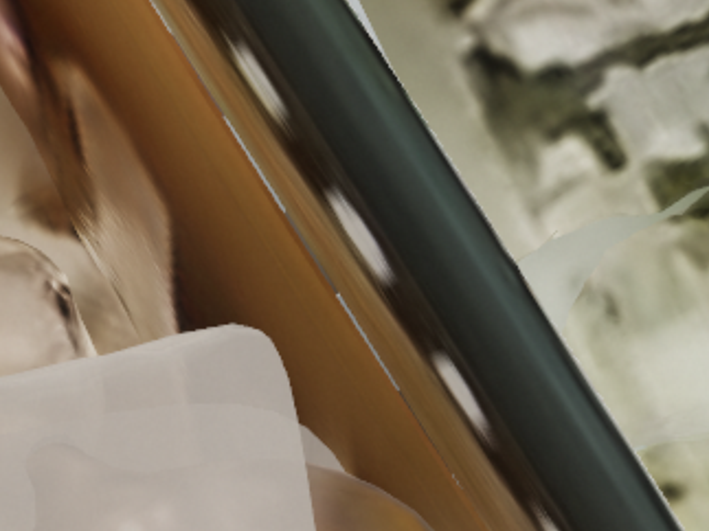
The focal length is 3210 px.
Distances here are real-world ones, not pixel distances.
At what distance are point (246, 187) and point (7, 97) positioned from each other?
67 mm

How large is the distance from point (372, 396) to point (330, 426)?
1.6 cm

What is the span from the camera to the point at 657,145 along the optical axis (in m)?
0.95

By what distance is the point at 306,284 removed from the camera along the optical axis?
1.328 ft

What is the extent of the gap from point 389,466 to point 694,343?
54.9 centimetres

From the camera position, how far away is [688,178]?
0.95 meters

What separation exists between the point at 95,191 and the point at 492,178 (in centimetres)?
50.7

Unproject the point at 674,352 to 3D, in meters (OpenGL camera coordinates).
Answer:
(0.094, -0.026, -0.950)

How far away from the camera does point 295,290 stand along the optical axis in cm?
40.5

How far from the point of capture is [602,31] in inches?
37.88

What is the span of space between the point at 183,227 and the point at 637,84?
21.21 inches

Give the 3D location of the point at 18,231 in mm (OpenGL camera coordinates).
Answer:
(-48, 5, -455)

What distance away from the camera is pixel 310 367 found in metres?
0.41

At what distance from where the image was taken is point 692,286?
37.46 inches

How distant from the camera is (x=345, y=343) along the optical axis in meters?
0.40

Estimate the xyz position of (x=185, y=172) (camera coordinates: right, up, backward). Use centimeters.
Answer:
(-2.2, 1.2, -41.5)

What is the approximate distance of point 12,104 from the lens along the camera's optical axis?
1.507ft
